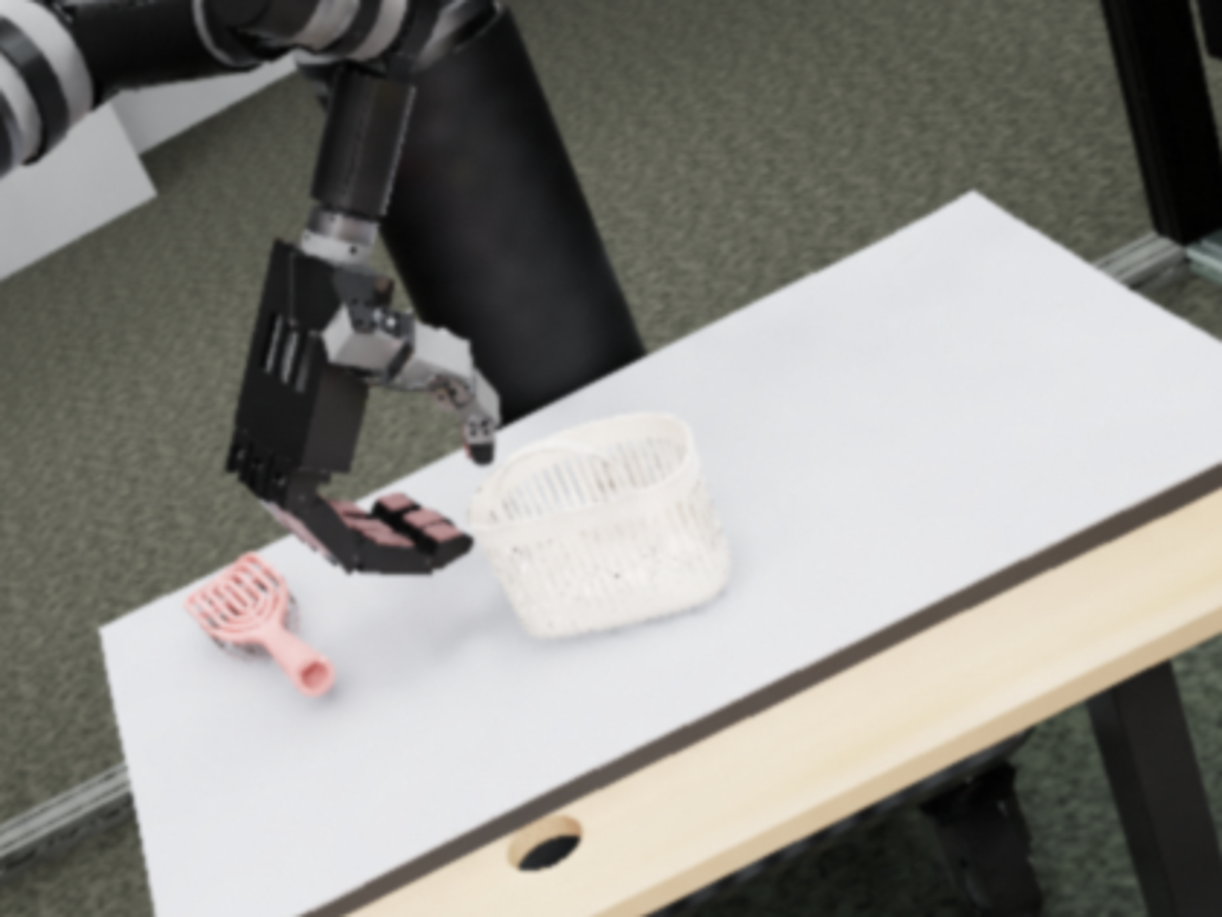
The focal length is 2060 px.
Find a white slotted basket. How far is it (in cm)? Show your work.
Pixel: (669, 500)
Endpoints: (490, 564), (707, 492)
Span in pixels = sqrt((707 - 490)^2 + (564 - 492)^2) = 229 px
True span ≈ 15.2 cm
Depth = focal length * true span / span in pixels = 2060 * 15.2 / 229 = 136.7 cm
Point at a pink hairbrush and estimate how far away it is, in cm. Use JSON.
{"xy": [271, 628], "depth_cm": 154.8}
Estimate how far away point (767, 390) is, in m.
1.583
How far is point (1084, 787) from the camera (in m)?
2.104
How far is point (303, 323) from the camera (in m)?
1.339
